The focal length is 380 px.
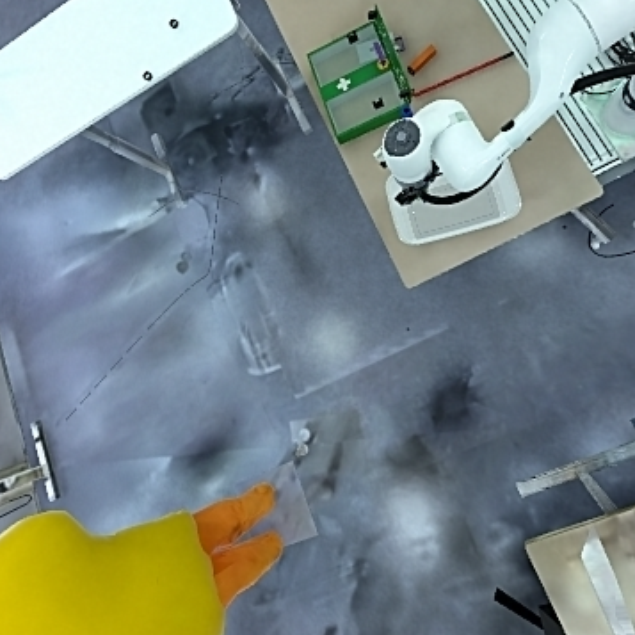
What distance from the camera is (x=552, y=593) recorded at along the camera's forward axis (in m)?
1.159

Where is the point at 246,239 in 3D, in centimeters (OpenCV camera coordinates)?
(-40.7, -47.8, 229.0)

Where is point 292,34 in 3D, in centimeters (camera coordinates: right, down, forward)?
(-8.4, -99.3, 123.5)

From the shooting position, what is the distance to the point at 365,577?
208.7 centimetres

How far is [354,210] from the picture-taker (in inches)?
81.14

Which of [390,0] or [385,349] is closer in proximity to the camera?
[390,0]

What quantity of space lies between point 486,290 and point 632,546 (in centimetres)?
108.3

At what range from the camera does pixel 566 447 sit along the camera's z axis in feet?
5.736

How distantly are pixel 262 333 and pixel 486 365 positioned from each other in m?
1.218

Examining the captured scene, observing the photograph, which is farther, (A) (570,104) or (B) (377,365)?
(B) (377,365)

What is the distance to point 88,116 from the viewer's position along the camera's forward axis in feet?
5.152

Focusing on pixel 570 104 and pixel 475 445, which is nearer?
pixel 570 104

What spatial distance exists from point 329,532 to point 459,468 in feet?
2.475

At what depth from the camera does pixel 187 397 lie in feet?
7.972

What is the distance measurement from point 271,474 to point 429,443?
874mm

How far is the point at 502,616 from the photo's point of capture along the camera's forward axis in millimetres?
1871

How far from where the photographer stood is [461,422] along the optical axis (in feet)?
6.245

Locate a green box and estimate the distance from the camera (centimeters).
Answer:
(342, 79), 112.3 centimeters
